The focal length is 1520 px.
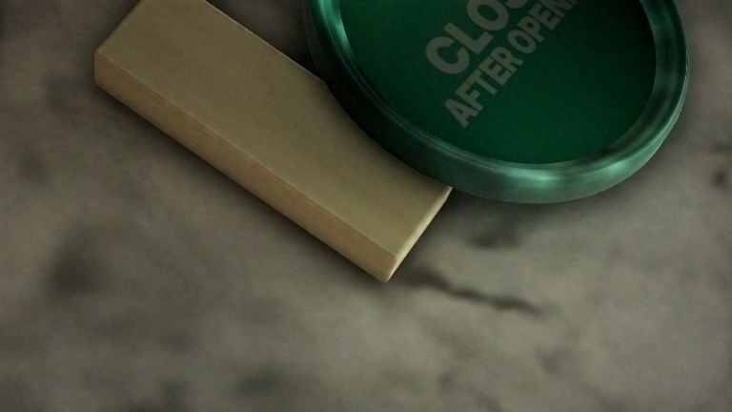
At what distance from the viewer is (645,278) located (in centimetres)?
32.5

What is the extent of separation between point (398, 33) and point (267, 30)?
0.104 feet

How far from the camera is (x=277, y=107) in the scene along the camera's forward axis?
1.021ft

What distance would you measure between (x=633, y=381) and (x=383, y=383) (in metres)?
0.05

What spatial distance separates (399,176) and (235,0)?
60mm

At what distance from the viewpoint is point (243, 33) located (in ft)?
1.04

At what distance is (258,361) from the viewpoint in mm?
305

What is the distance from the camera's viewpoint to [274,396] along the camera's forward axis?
0.30 meters

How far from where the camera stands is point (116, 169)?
31.6 centimetres

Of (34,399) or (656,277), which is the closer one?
(34,399)

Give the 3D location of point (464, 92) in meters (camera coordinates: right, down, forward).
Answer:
(0.021, -0.024, 0.318)

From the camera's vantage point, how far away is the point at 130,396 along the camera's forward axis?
29.8 cm

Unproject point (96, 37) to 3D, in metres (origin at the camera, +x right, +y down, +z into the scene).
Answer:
(-0.058, -0.036, 0.327)

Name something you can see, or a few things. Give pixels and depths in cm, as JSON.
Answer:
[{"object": "wooden block", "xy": [160, 65], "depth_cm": 31.1}]

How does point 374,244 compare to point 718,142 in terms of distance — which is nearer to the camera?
point 374,244

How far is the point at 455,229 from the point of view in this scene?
12.71 inches

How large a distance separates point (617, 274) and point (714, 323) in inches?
0.91
